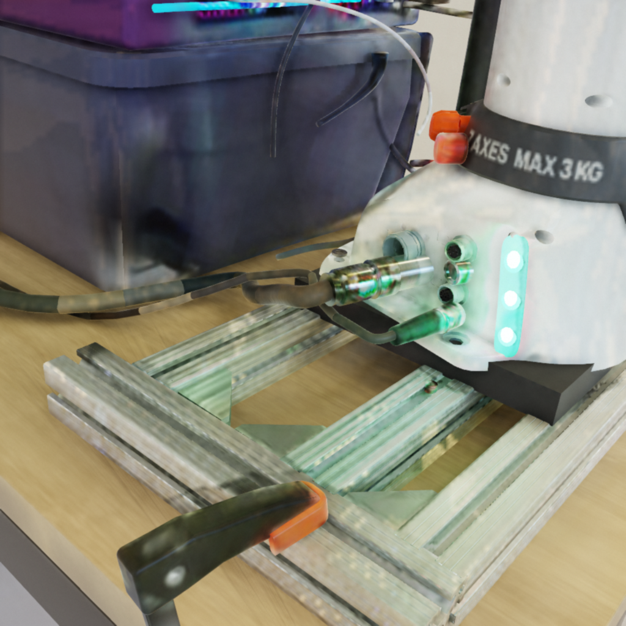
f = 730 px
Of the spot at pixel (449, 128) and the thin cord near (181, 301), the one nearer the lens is the spot at pixel (449, 128).
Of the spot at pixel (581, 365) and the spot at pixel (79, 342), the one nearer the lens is the spot at pixel (581, 365).
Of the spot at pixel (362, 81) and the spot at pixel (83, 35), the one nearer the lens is the spot at pixel (83, 35).
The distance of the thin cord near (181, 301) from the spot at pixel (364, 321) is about 13.5 cm.
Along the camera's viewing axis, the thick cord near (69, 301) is 55.2 cm out.
